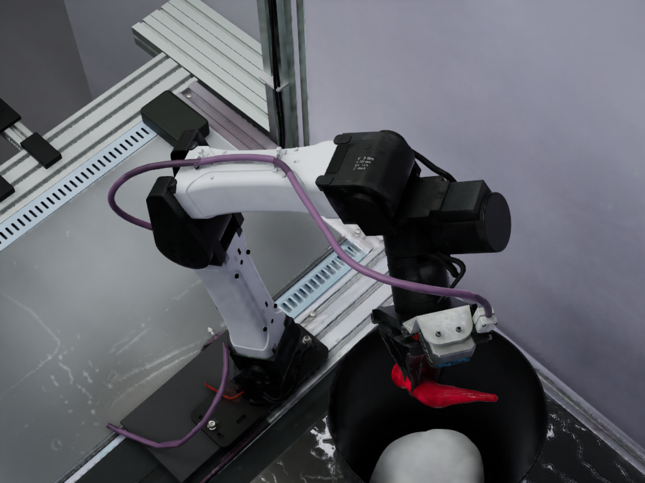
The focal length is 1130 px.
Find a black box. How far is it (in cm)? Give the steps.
Location: (165, 109)
Endpoints: (161, 137), (188, 104)
Apparent span = √((188 - 161)² + (137 - 104)²) = 43 px
Physical span ≈ 6.6 cm
Distance from the camera = focal length × physical span / apparent span = 1130 × 6.6 / 43 = 173.4 cm
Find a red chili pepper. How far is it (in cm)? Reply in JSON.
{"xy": [426, 391], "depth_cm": 114.2}
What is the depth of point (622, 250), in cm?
128.8
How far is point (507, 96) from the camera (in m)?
1.269
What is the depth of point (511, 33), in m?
1.194
